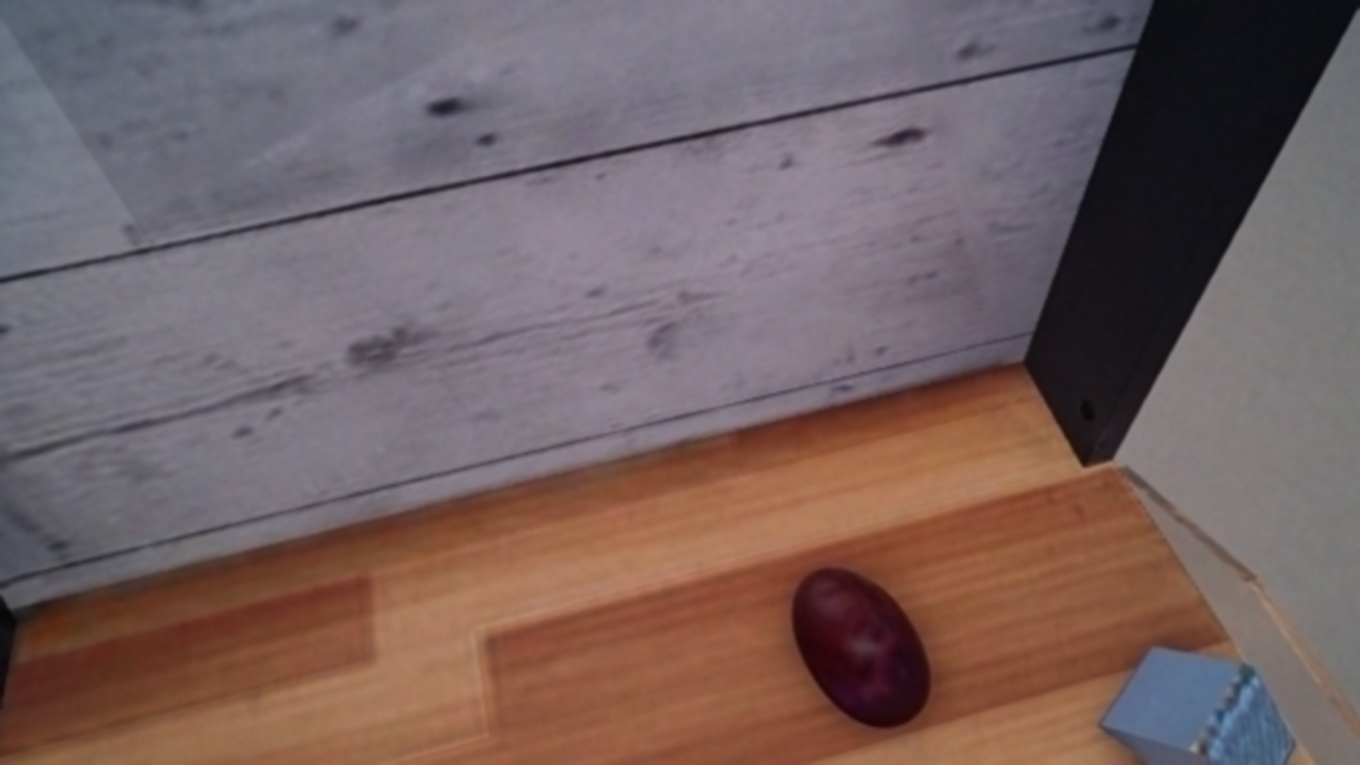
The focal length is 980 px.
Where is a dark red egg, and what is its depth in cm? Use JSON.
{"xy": [851, 625], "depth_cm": 26.2}
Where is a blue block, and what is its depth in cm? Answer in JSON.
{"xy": [1167, 723], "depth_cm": 24.4}
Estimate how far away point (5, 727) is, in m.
0.272
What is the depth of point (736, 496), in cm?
30.6
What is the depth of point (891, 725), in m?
0.258
